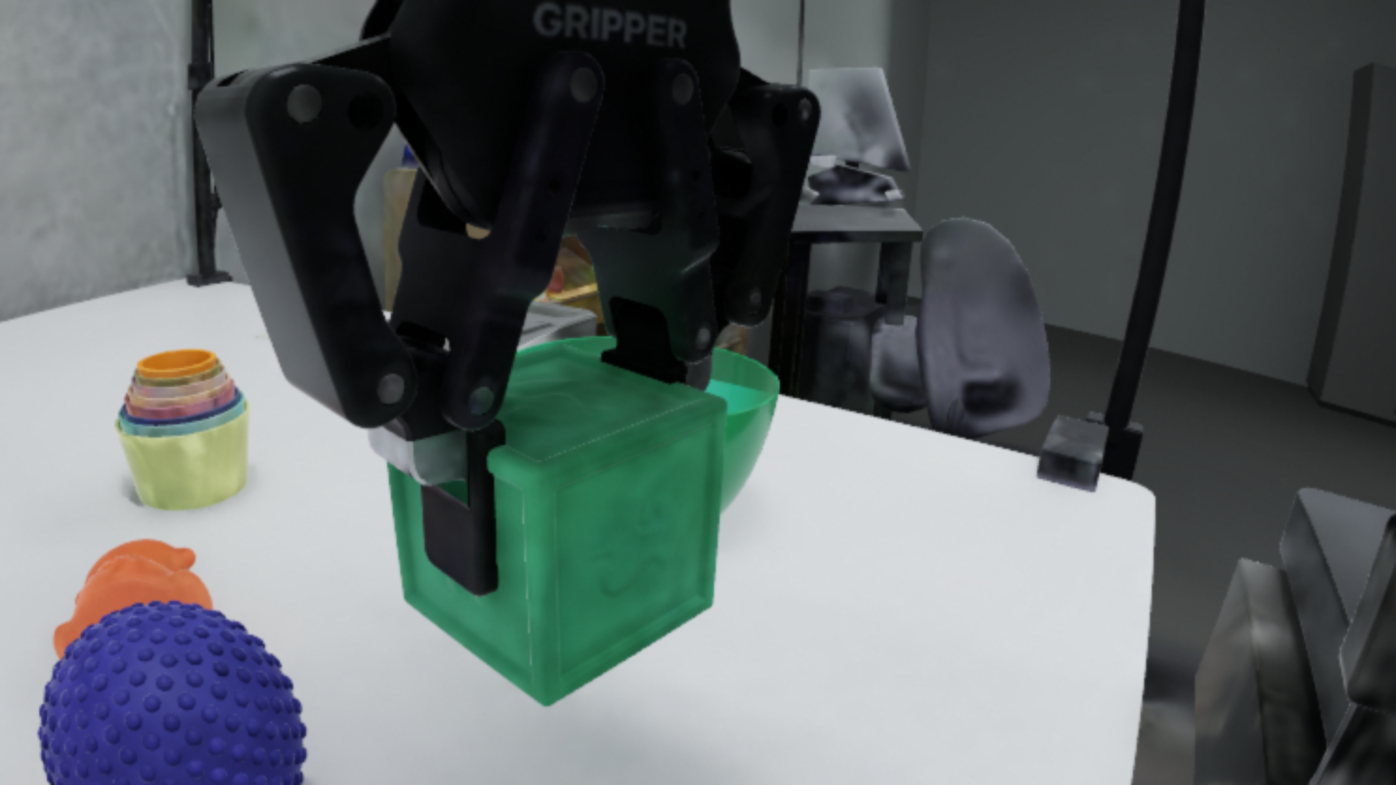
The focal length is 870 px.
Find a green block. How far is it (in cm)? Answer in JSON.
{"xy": [622, 541], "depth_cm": 17.4}
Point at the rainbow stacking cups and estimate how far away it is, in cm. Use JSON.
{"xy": [190, 479], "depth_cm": 45.9}
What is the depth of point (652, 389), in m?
0.192
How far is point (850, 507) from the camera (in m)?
0.509
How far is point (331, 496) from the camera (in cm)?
49.6
